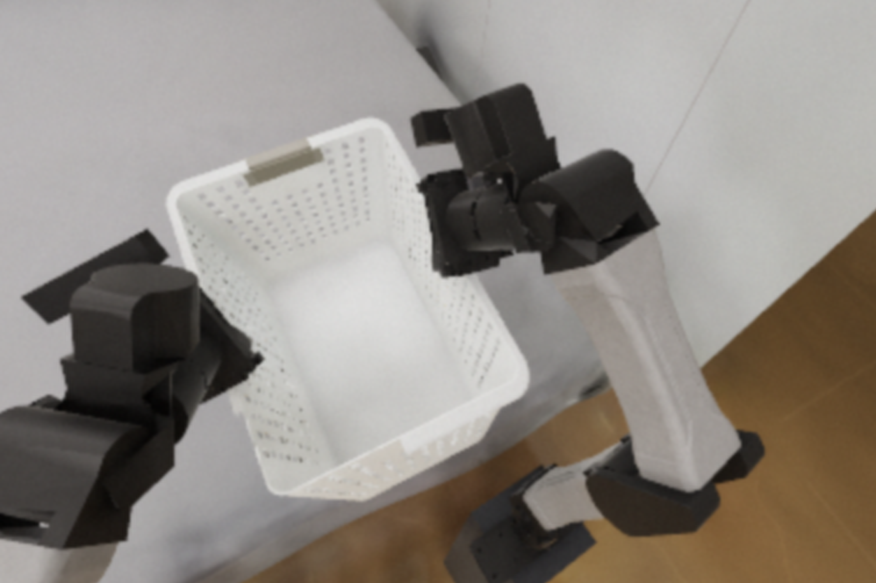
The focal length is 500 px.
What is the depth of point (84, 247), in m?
0.922
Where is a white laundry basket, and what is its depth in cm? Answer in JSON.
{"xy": [361, 317], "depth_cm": 74.9}
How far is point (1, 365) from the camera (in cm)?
78.3
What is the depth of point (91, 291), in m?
0.287
